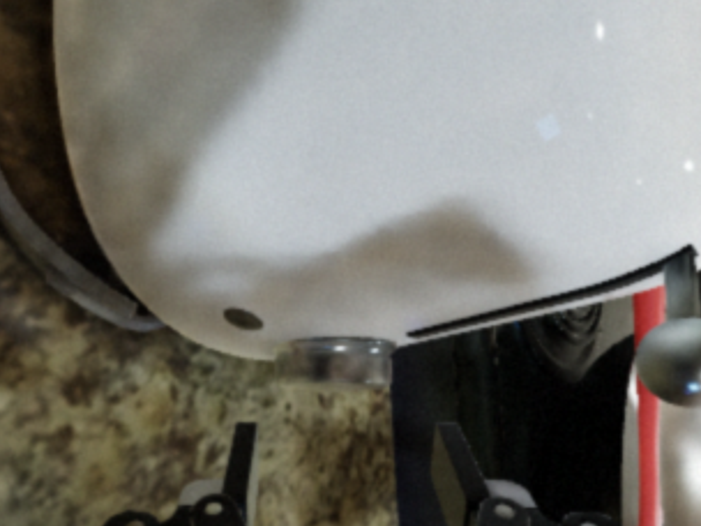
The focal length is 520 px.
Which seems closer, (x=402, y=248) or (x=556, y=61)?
(x=556, y=61)

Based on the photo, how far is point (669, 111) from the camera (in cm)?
9.3

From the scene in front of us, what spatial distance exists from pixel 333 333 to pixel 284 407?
10.5cm

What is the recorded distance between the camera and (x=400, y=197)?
111 millimetres

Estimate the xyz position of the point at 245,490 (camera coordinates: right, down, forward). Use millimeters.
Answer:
(-29, 62, 132)

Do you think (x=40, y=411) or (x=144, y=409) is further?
(x=144, y=409)

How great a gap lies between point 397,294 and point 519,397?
0.24m

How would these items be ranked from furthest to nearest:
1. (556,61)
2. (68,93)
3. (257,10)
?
(68,93) > (257,10) > (556,61)

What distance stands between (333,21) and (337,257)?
0.166 feet

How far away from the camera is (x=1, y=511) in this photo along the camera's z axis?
0.499ft

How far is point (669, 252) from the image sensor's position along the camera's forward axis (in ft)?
0.40

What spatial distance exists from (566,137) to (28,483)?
187mm

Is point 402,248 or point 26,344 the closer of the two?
point 402,248

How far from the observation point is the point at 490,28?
9.1cm

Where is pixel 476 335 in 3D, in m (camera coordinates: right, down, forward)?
(0.067, 0.042, 0.292)

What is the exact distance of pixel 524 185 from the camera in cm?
10.2

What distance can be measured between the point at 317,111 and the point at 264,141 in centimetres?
1.6

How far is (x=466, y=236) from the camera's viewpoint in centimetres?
11.4

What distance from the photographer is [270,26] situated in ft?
0.36

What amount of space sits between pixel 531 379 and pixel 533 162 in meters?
0.29

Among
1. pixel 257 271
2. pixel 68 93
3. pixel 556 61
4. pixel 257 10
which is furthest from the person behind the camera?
pixel 68 93

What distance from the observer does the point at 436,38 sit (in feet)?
0.31

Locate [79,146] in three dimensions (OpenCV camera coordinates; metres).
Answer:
(-0.086, -0.036, 0.160)
